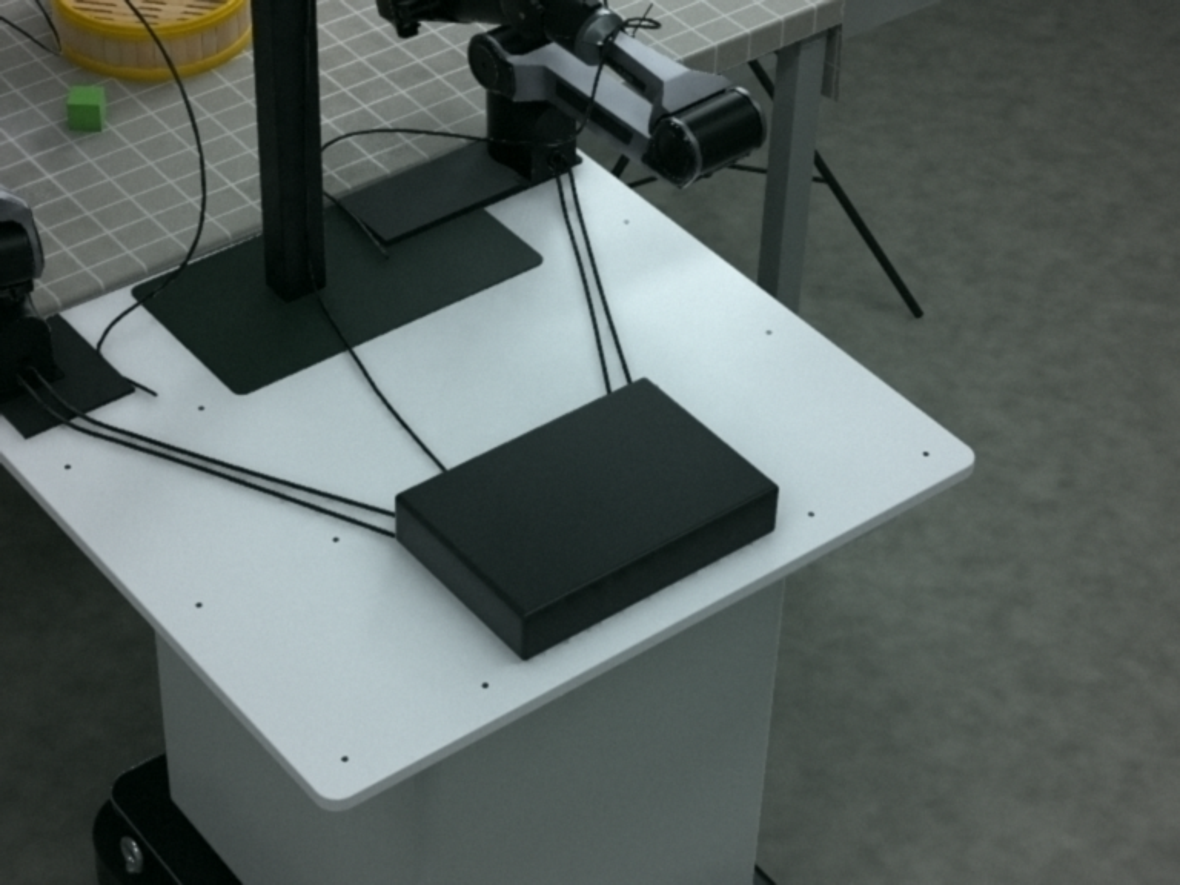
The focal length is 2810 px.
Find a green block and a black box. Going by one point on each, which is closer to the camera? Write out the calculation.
Green block: at (80, 99), depth ≈ 288.5 cm
Black box: at (583, 520), depth ≈ 240.0 cm
Depths: 240.0 < 288.5
Closer: black box
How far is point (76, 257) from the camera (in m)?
2.737
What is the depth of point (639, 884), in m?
2.734
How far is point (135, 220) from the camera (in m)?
2.785
